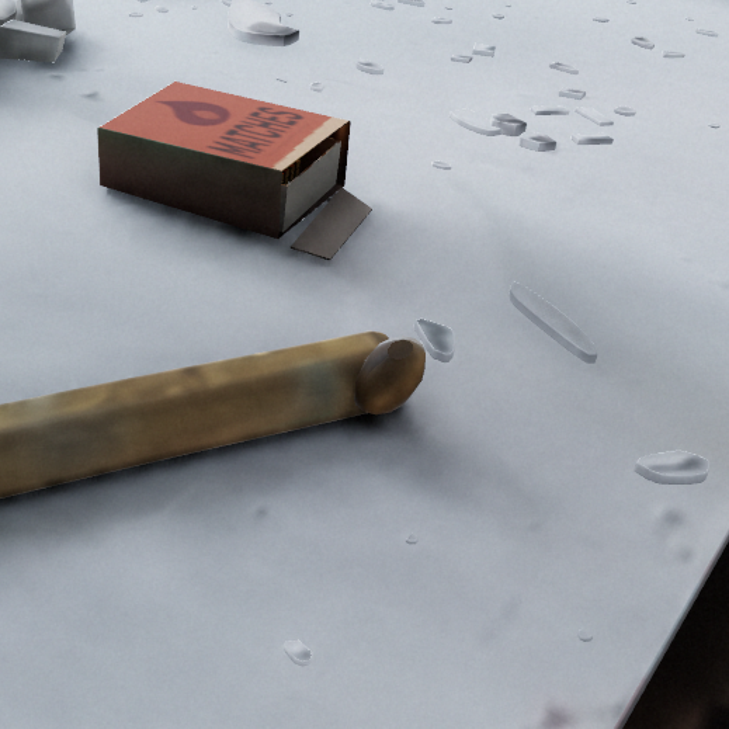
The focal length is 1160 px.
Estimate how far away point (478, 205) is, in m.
0.318
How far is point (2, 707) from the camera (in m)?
0.166
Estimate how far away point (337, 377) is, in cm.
22.4
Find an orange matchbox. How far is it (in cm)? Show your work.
Position in the image: (301, 167)
Edges: (112, 119), (353, 195)
Size in pixels = √((353 − 112)² + (195 − 119)²) = 253 px
True size ≈ 6.7 cm
Depth = focal length × true size / size in pixels = 1160 × 6.7 / 253 = 30.7 cm
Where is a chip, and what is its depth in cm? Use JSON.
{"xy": [544, 315], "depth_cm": 26.6}
